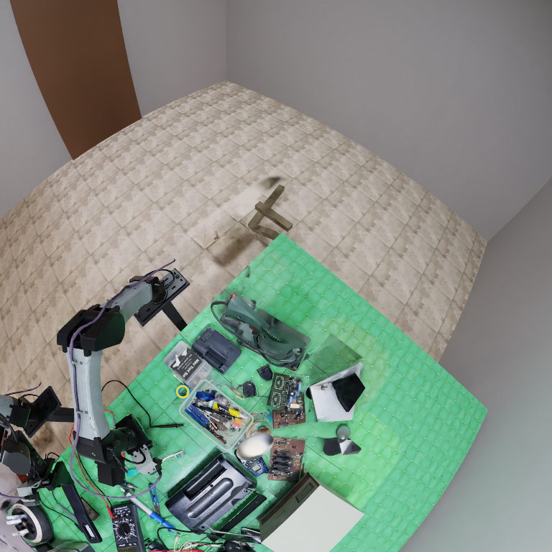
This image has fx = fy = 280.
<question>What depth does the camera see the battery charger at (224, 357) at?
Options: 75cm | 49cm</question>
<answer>75cm</answer>
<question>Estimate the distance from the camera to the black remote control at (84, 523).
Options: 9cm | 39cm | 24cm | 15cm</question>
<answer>39cm</answer>
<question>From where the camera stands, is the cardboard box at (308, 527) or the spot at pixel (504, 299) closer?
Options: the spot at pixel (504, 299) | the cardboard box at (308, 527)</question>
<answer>the cardboard box at (308, 527)</answer>
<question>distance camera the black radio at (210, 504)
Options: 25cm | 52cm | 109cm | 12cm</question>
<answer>52cm</answer>
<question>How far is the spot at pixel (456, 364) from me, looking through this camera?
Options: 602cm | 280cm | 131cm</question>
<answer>131cm</answer>
